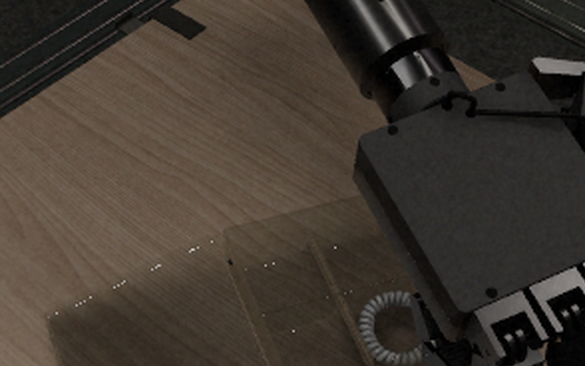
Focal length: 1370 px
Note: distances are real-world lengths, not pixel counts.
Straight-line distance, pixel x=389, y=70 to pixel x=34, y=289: 0.35 m.
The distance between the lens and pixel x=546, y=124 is 0.66 m.
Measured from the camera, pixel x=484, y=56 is 2.04 m away.
